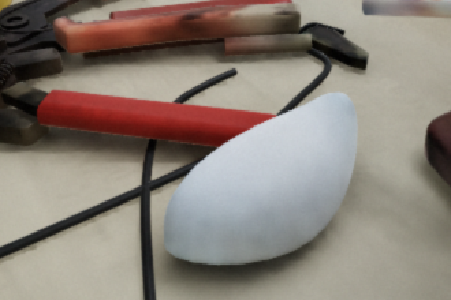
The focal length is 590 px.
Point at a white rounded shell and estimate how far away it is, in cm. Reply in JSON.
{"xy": [242, 195], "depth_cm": 15.1}
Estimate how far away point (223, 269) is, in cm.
16.2
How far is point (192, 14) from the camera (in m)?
0.26
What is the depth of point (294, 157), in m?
0.16
